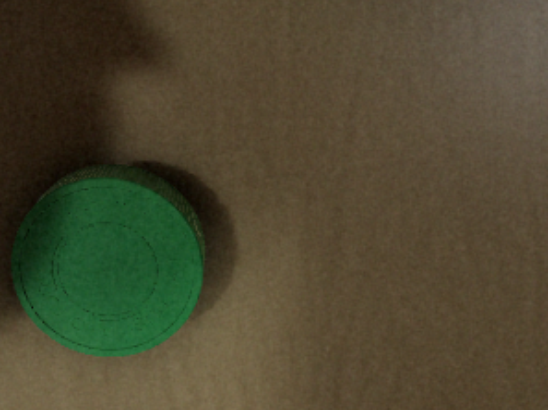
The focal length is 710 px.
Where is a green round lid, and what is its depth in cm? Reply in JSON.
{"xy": [78, 265], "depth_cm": 25.6}
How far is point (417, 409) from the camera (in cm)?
28.9
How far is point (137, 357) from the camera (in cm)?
28.4
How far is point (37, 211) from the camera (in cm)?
25.1
